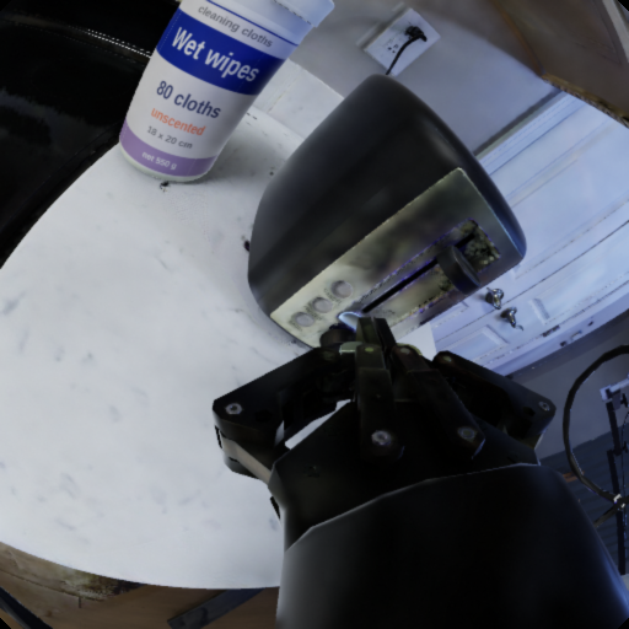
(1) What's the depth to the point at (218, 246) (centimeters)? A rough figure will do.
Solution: About 25 centimeters.
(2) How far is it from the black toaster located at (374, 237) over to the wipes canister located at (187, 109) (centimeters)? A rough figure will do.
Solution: Best guess: 18 centimeters.
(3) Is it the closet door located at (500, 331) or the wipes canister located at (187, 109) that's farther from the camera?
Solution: The closet door, I'd say.
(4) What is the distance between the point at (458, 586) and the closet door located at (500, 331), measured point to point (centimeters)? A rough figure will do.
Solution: Approximately 124 centimeters.
